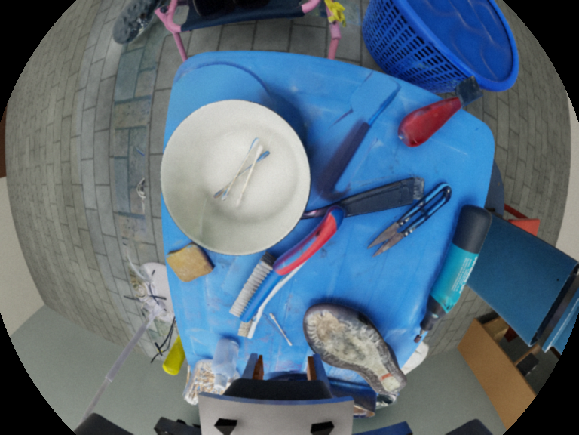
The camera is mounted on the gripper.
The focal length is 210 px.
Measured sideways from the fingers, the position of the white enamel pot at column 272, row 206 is 1.4 cm to the left.
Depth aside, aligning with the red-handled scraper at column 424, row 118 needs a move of 13.0 cm to the right and 18.1 cm up.
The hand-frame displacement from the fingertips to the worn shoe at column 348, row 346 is 7.4 cm to the right, 6.8 cm down and 11.0 cm forward.
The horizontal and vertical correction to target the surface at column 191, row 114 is 6.5 cm to the left and 15.9 cm up.
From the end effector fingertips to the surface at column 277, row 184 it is 14.9 cm.
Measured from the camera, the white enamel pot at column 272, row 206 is 20.0 cm away.
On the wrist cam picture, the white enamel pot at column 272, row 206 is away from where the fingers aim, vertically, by 9.8 cm up.
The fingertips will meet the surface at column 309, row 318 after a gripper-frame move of 2.5 cm to the right, 2.8 cm down and 11.7 cm forward.
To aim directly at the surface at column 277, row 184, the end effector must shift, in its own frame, up.
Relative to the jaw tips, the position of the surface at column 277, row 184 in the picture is higher.
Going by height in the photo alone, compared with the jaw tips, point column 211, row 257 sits higher.
